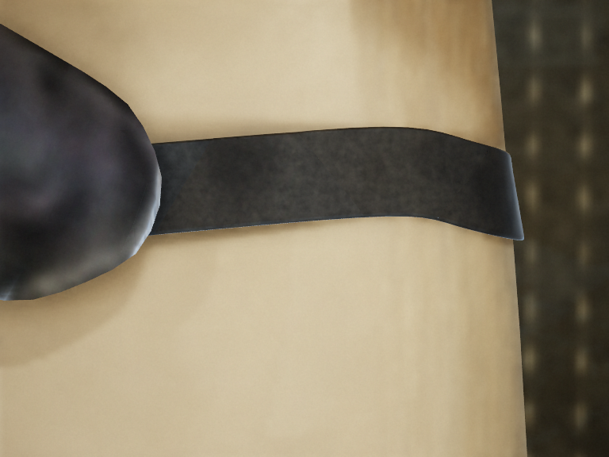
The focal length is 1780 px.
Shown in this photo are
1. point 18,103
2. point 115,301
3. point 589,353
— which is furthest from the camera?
point 589,353

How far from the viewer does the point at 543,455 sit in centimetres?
80.4

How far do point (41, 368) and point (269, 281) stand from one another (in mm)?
58

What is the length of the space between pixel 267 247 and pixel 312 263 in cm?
1.2

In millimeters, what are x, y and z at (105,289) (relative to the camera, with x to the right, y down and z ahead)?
(-48, 15, 428)

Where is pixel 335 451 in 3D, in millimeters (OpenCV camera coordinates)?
(7, 53, 425)

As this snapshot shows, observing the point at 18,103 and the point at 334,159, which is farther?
the point at 334,159

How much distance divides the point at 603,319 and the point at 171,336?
419mm

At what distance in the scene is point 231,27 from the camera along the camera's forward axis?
17.27 inches

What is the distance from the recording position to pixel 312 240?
0.43 meters

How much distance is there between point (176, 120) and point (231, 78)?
0.056 feet

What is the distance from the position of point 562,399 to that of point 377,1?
0.40 metres

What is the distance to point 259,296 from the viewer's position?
429 mm

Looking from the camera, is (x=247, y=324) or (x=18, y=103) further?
(x=247, y=324)

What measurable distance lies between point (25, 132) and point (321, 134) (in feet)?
0.25

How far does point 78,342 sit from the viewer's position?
0.43 meters

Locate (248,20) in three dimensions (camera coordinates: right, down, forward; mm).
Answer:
(-14, -51, 439)

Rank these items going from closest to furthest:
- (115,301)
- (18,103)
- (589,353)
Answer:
(18,103) < (115,301) < (589,353)

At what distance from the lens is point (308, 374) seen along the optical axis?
0.43 metres

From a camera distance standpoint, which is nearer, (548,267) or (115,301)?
(115,301)

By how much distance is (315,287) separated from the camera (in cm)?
43.0

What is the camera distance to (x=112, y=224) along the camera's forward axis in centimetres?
40.0

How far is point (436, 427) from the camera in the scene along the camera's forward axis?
1.409ft
